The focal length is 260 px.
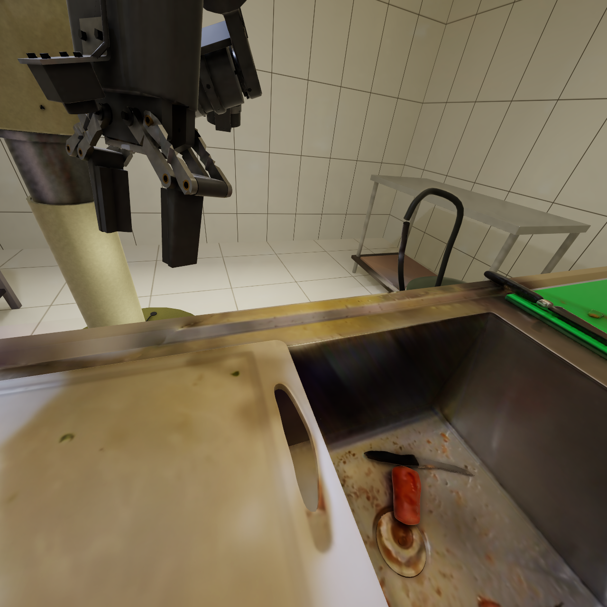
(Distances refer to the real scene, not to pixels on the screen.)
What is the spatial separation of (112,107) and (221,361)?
250 millimetres

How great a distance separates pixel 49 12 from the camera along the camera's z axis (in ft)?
1.407

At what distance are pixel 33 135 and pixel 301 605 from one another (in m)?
0.832

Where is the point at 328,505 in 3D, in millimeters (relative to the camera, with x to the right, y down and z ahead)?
(20, 163, 207)

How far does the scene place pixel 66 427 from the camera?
0.763 feet

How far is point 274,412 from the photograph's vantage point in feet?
0.877

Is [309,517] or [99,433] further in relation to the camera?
[99,433]

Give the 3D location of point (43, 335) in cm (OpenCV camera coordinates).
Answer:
(-32.5, 4.0, 32.1)

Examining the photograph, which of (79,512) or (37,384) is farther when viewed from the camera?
(37,384)

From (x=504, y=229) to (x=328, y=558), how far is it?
151.3 cm

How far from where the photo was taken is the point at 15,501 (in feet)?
0.614

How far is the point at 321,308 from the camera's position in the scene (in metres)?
0.435

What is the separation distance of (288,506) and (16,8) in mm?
810

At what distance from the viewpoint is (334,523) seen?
19.8 cm

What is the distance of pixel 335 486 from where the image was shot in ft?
0.715

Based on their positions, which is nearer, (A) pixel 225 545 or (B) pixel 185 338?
(A) pixel 225 545

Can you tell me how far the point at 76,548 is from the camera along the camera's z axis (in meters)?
0.171
